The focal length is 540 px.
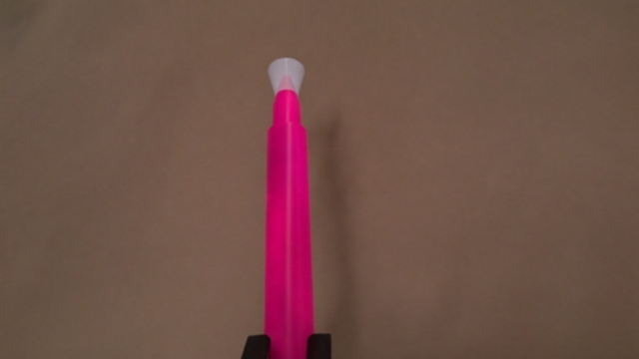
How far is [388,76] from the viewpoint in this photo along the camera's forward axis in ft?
0.95

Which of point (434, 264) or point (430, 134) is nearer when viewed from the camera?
point (434, 264)

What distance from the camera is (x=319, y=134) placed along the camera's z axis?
0.902 feet

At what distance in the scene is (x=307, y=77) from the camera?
291 mm

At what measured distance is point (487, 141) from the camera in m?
0.27

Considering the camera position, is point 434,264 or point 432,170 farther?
point 432,170

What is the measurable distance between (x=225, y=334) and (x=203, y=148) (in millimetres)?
94

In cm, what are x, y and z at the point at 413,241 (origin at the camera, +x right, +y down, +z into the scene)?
(4.3, 2.9, 24.8)

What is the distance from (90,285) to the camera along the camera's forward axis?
24.2 centimetres

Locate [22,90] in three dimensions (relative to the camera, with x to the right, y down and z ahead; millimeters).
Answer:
(-160, -48, 292)

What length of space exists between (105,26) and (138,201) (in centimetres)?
11.6

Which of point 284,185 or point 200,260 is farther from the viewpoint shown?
point 200,260

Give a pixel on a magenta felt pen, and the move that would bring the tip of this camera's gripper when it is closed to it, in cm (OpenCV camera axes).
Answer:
(293, 170), offset (-0.1, -5.8, 2.5)

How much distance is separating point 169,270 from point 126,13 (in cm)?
16.1

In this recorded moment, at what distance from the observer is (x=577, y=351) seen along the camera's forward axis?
0.739ft

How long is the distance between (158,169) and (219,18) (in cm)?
10.0

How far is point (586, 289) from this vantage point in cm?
23.7

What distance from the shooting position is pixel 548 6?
12.20 inches
